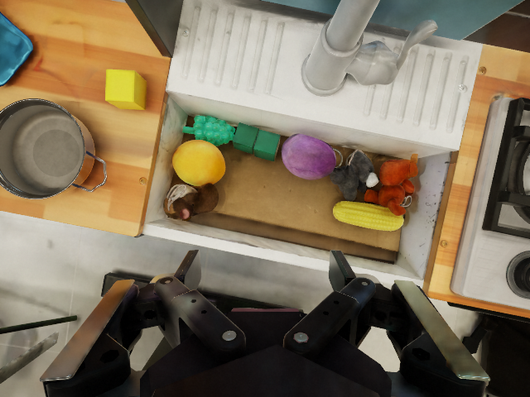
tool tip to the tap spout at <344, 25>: 173 millimetres
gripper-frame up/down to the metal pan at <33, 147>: 67 millimetres up
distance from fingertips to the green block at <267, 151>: 207 millimetres
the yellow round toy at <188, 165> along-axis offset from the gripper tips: 157 millimetres
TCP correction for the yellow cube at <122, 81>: 139 millimetres to the left, then 133 millimetres up
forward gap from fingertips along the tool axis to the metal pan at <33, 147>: 128 millimetres
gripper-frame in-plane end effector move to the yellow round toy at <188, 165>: 92 millimetres to the left, then 43 millimetres up
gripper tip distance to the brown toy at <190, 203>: 181 millimetres
